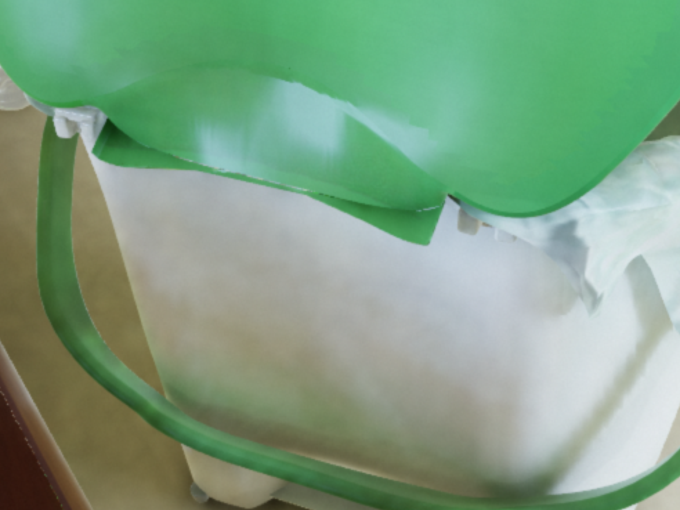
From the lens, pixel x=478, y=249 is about 0.380 metres away.
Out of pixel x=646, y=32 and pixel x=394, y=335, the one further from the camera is pixel x=394, y=335.
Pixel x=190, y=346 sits 0.481 metres from the camera.
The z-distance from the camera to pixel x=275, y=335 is 0.468 metres.
